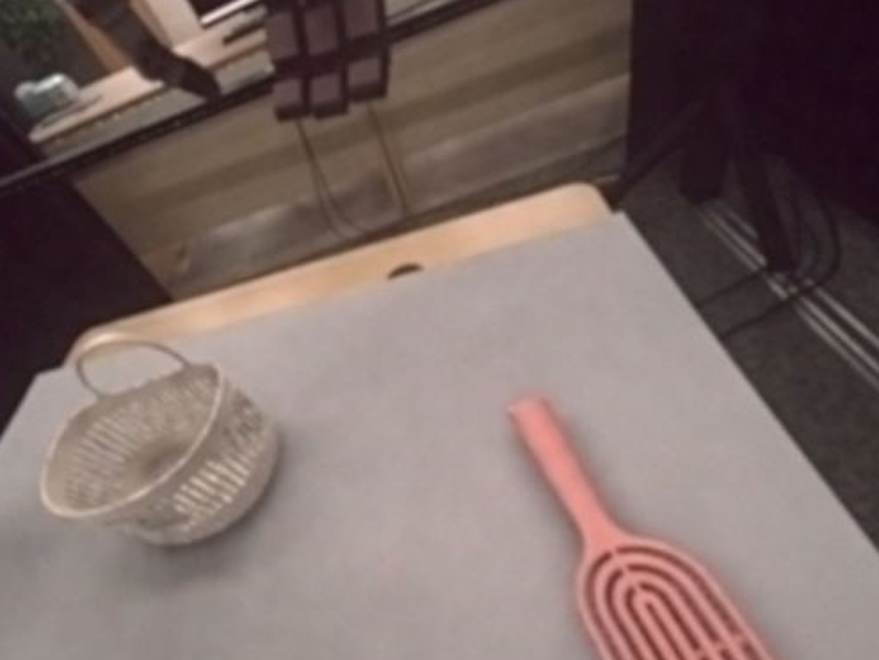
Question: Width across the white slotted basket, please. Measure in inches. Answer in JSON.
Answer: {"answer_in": 7.2}

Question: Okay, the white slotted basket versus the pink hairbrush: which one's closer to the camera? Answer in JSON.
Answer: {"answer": "pink hairbrush"}

